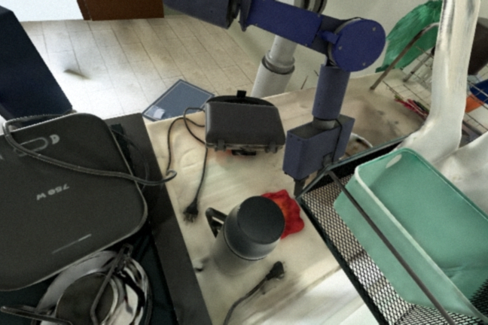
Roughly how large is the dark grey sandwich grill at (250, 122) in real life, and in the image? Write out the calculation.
Real span ≈ 21.6 cm
Endpoints: (204, 124), (281, 122)
Span in pixels = √((281 - 204)² + (124 - 122)²) = 77 px
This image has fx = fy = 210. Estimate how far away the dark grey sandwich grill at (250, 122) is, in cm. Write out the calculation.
Distance = focal length × real span / span in pixels = 210 × 21.6 / 77 = 58.9 cm
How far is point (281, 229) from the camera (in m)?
0.27
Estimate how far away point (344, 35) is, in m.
0.24
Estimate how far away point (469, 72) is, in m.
0.69
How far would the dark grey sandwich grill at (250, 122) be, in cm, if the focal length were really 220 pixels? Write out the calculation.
Distance = focal length × real span / span in pixels = 220 × 21.6 / 77 = 61.7 cm
